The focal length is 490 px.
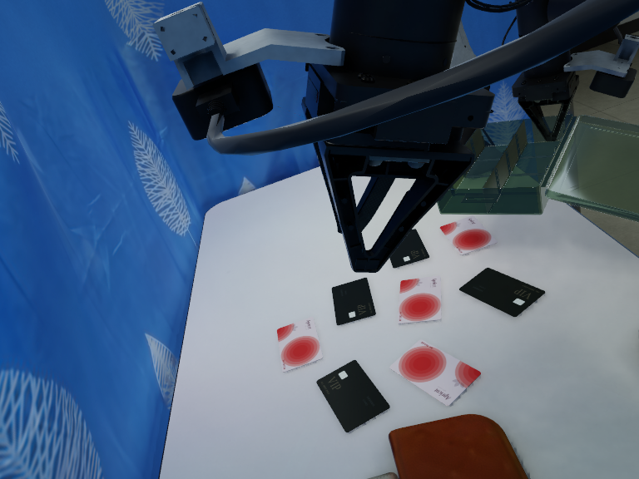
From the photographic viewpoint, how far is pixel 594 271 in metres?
0.598

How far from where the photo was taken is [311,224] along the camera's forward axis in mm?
916

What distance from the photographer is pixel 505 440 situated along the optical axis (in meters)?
0.441

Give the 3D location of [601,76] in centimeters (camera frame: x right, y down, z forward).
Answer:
(34.1, -19.8, 61.5)

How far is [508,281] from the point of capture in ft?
2.052

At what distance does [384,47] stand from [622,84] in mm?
535

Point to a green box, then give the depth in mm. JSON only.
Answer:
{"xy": [623, 184], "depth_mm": 575}

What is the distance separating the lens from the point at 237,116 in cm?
22.5

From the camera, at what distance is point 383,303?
668mm

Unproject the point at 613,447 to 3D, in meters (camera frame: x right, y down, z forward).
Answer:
(0.246, 0.175, 0.424)

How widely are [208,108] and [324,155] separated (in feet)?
0.168

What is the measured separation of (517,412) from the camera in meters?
0.477

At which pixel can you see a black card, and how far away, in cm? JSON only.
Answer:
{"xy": [349, 392], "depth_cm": 55.7}

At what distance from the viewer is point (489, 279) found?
0.639m

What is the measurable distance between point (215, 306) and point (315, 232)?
0.224 m

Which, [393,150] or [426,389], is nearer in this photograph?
[393,150]

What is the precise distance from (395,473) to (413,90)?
448 mm

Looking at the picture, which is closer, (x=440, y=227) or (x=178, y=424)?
(x=178, y=424)

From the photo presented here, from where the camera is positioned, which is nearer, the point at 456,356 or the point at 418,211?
the point at 418,211
